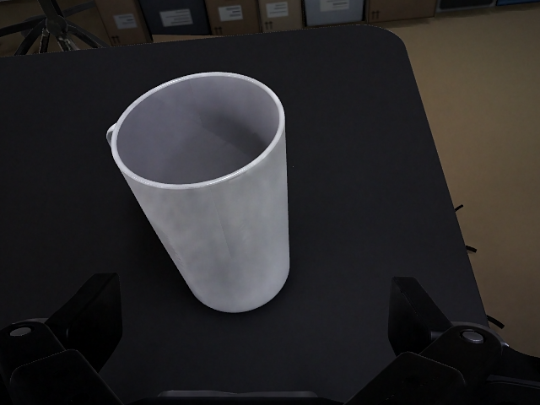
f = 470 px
the spot at (275, 279) observed depth (inches) = 11.3
the spot at (168, 328) observed depth (inches) = 11.7
the white mug at pixel (229, 170) observed depth (inches) = 11.8
the spot at (171, 281) observed depth (inches) = 12.6
the spot at (409, 147) observed depth (inches) = 14.8
the spot at (315, 303) observed depth (inches) = 11.7
the spot at (88, 136) range from camera (inches) = 17.0
measured depth of the spot at (466, 335) (inches) = 4.1
